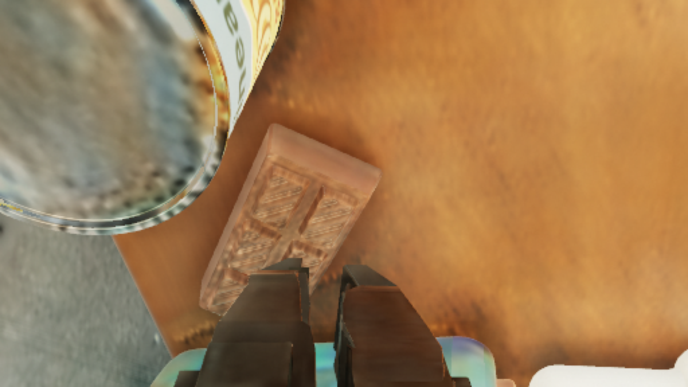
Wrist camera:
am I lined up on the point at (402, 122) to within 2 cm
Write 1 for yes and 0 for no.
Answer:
0
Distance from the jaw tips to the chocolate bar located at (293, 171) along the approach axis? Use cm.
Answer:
2.6 cm
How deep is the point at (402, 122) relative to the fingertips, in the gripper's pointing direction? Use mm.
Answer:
32 mm
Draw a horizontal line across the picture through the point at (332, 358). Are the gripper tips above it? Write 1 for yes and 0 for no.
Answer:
1
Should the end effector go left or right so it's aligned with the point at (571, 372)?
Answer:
right
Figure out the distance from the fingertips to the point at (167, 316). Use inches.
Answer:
3.7 in
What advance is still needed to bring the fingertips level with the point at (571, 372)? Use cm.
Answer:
4.1 cm
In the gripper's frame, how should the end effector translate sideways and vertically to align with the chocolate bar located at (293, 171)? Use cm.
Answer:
0.8 cm to the left, then 2.0 cm up
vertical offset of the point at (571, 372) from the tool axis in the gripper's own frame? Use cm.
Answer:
4.9 cm down
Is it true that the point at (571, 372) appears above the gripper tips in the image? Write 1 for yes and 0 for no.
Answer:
0
